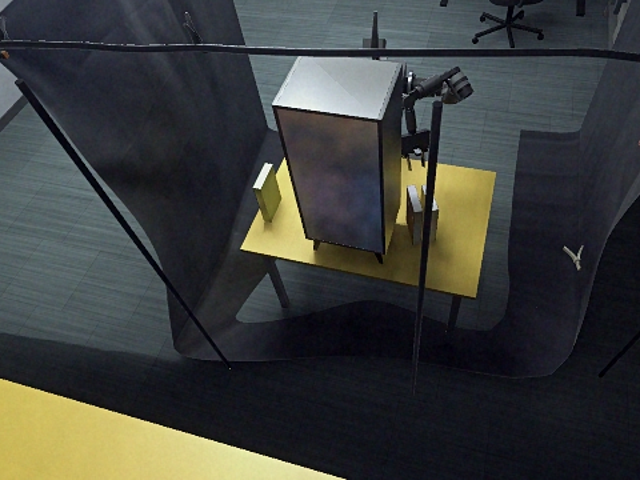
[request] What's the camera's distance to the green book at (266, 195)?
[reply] 255 cm
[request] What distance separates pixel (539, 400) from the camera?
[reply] 269 cm
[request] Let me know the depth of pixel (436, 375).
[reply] 285 cm
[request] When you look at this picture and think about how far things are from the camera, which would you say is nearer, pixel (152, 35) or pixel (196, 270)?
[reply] Pixel (152, 35)
